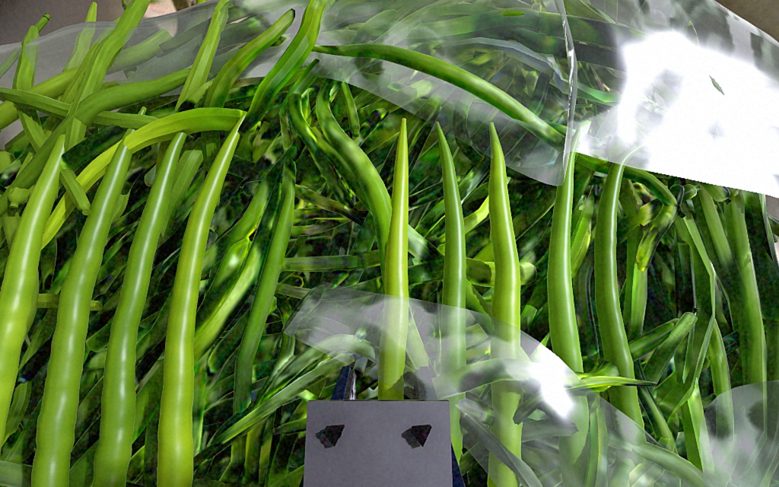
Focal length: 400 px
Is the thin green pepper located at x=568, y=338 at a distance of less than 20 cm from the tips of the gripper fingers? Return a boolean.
True

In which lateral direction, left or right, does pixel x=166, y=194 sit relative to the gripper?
Left

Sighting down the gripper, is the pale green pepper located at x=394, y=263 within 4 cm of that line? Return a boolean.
False

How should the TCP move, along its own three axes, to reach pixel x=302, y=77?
Left by 4.7 cm, up by 15.4 cm and forward by 6.4 cm

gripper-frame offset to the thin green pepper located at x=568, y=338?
Right by 8.6 cm, up by 2.4 cm and forward by 0.7 cm

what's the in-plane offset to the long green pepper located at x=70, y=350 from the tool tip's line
Left by 14.9 cm and up by 1.8 cm

